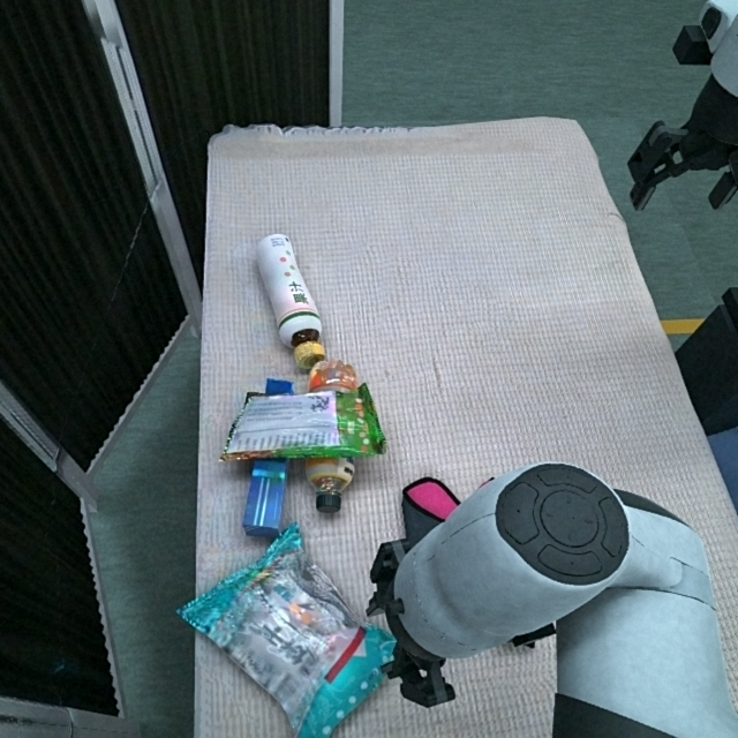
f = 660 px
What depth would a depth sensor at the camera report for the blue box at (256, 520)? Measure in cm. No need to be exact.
Roughly 79 centimetres from the viewpoint.

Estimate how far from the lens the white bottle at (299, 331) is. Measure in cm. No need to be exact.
92 centimetres or so.

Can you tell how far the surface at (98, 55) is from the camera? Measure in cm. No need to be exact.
Depth: 103 centimetres.

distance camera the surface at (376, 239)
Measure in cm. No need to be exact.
The surface at (376, 239) sits about 109 centimetres away.

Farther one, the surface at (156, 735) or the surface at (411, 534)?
The surface at (156, 735) is farther.

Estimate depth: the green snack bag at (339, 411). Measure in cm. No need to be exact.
It's roughly 83 centimetres from the lens.

